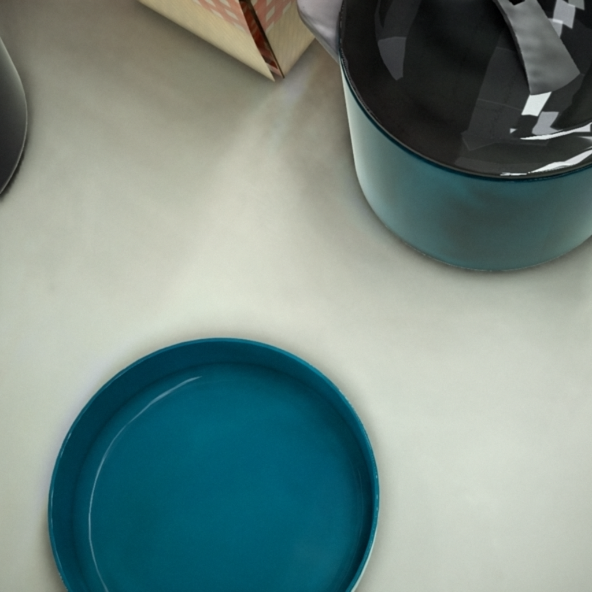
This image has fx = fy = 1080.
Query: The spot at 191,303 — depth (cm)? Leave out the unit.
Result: 42.1
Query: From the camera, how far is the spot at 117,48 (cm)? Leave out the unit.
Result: 46.8
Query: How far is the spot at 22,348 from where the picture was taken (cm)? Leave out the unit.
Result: 42.0
